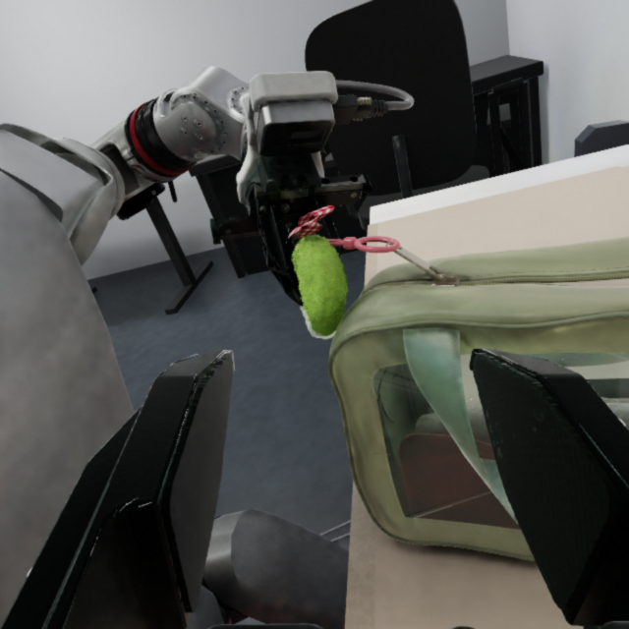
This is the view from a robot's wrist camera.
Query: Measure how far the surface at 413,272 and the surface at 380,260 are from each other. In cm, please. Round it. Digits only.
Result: 40
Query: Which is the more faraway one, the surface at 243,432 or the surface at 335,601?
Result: surface at 243,432
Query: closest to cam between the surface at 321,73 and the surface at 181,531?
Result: surface at 181,531
